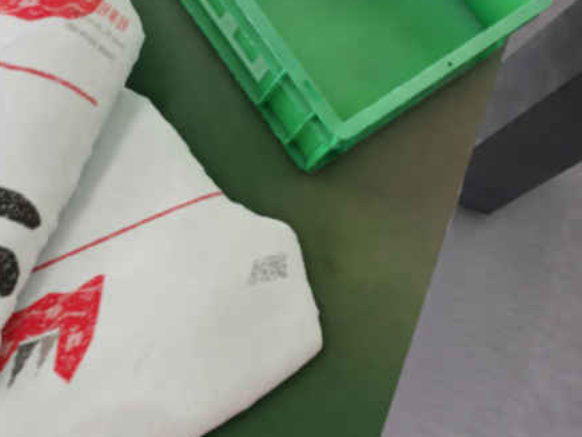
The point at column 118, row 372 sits 44.8 in from the camera.
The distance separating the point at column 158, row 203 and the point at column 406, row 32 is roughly 14.0 in.
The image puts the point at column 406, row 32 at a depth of 52.9 in.
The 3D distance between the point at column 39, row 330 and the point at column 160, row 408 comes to 5.3 in.
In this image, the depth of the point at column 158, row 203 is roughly 46.5 in.
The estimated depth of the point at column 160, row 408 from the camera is 45.2 in.
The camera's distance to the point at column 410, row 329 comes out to 49.8 in.
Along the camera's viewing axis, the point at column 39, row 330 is 44.3 in out.
